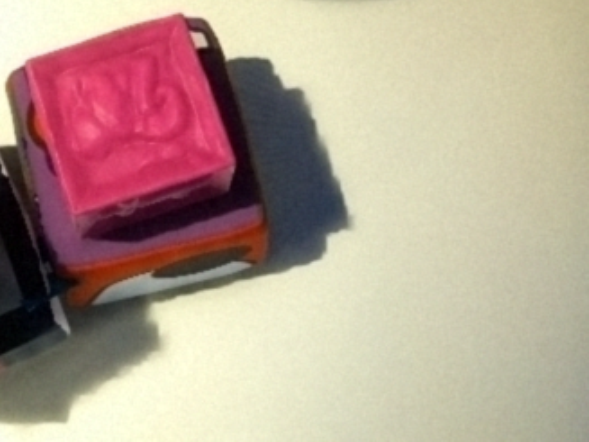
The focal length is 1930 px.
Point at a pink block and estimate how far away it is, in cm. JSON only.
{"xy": [139, 96], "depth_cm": 61.1}
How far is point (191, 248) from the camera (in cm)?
66.0
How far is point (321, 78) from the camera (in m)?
0.748
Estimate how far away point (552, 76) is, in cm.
74.9
